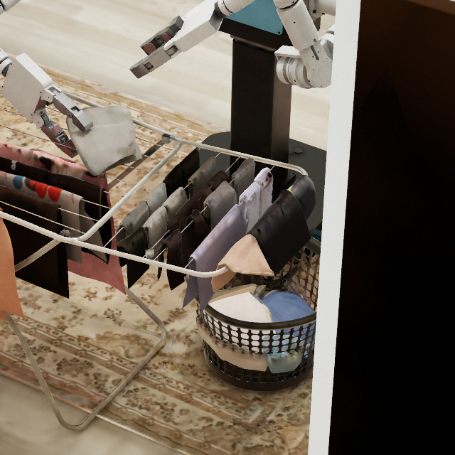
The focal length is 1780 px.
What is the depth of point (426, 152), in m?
3.076
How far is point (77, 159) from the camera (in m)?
6.104
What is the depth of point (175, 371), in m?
5.240
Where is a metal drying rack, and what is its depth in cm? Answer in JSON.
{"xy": [63, 237], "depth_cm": 454.1}
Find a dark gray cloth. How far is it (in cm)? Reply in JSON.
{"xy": [301, 186], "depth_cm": 461.4}
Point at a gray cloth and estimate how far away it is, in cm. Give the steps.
Pixel: (119, 131)
Endpoints: (75, 147), (134, 125)
Size in the image = √((134 - 75)² + (147 - 125)²) = 63 px
True size ≈ 17.6 cm
Depth = focal length × true size / size in the image = 1780 × 17.6 / 63 = 497.3 cm
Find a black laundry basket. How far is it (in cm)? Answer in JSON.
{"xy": [234, 379], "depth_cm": 516.4}
